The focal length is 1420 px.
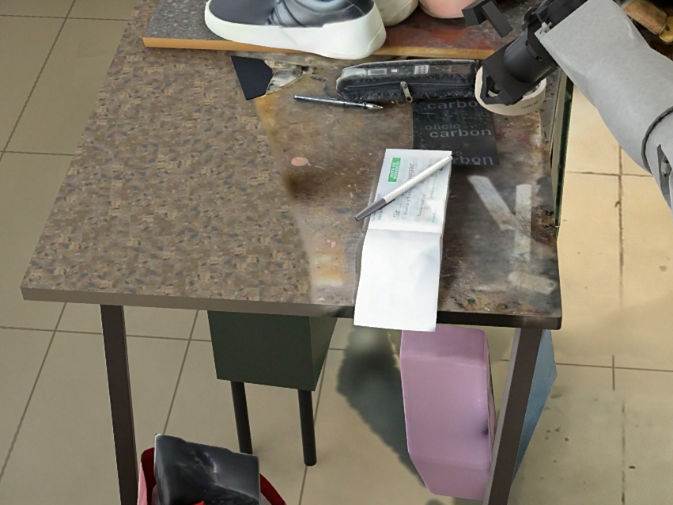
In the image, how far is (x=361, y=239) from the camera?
6.004 feet

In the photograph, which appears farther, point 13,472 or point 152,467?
point 13,472

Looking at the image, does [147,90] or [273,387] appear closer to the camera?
[147,90]

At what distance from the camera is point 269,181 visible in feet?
6.309

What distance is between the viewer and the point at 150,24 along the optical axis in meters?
2.163

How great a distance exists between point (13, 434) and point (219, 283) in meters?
1.462

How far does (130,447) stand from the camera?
2.178 m

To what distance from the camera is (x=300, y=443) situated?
303.3cm

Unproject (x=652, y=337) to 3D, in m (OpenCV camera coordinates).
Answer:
(0.720, 0.193, 3.220)

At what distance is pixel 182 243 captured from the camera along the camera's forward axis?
183.8cm

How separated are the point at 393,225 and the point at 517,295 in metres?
0.195

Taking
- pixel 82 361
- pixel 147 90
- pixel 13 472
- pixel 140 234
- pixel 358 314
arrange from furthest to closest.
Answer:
pixel 82 361 > pixel 13 472 > pixel 147 90 > pixel 140 234 > pixel 358 314

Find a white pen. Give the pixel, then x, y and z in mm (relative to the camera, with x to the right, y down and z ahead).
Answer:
(390,195), at (71, -74, 1859)

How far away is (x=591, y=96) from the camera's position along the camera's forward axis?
1.613m

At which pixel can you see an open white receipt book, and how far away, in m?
(412,291), 1.747 m

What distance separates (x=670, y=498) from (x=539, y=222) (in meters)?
1.251

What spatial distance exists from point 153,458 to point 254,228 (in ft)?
1.493

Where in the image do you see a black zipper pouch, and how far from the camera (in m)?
(427,83), 2.026 m

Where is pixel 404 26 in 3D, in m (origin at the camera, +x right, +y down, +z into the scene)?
(0.102, -0.339, 2.132)

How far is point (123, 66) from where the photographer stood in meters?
2.136
